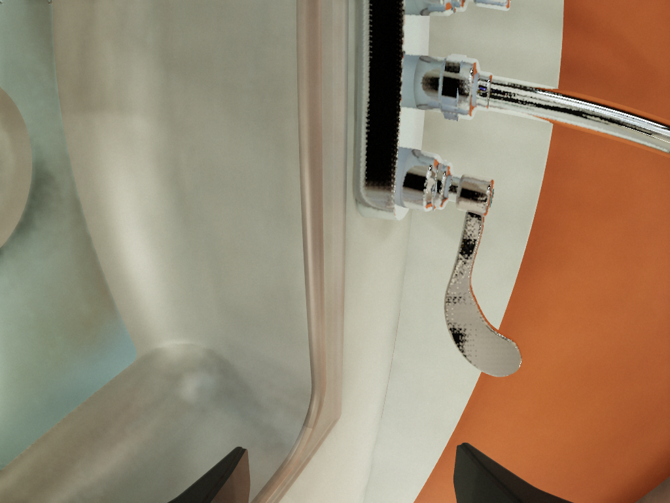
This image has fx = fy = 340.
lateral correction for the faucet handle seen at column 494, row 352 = 87 mm to the right
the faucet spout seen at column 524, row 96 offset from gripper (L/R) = 80 mm to the right
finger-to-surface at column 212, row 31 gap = 167 mm
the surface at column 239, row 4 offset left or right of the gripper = 43 mm to the left
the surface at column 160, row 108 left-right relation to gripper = left
